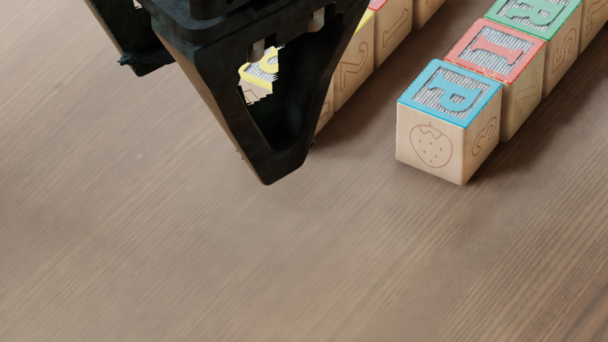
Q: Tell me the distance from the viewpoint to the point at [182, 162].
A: Close to 88.2 cm.
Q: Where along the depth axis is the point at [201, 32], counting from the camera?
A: Looks like 61.4 cm.
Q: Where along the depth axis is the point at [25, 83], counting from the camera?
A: 91.6 cm or so.
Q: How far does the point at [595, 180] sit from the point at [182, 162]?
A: I get 15.7 cm.
